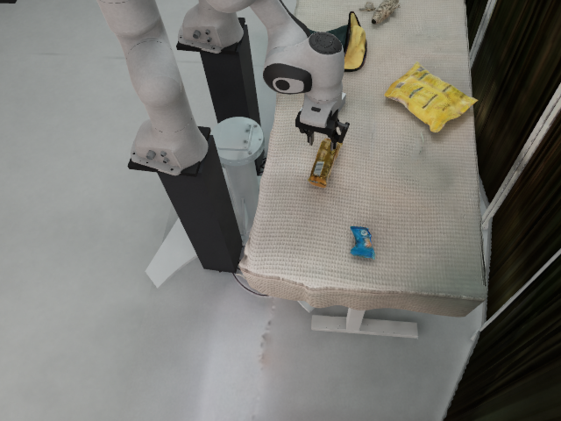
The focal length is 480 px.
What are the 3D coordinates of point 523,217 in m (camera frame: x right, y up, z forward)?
(0.797, -0.022, 1.547)

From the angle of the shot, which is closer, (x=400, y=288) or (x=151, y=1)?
(x=151, y=1)

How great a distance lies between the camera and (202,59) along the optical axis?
5.479 ft

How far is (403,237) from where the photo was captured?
122.9cm

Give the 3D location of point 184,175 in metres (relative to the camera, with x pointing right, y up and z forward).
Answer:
(-0.280, 0.101, 1.398)

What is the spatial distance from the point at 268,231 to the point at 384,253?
0.305 m

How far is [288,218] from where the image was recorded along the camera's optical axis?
127.5cm

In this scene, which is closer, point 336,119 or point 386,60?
point 336,119

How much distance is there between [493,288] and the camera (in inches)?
67.92

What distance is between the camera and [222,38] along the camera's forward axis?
1575 millimetres

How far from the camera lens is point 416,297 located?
1.185 metres

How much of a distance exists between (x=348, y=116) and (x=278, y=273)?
21.65 inches

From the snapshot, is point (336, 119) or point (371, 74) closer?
point (336, 119)

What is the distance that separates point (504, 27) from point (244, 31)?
90.8 cm

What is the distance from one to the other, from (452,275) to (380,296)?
0.183 metres

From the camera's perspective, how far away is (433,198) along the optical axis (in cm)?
128.3

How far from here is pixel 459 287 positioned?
1.153m
